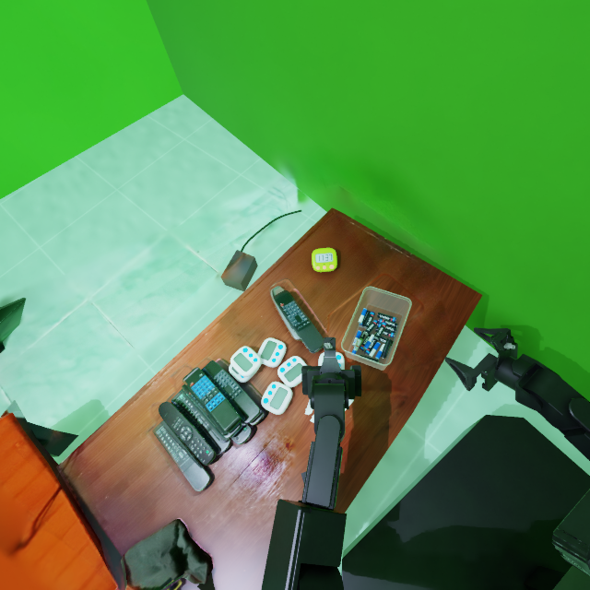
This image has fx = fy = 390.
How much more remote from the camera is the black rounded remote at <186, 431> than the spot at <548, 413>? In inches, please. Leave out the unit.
7.8
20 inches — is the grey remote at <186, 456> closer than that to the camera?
No.
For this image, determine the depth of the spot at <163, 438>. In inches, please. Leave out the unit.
37.3
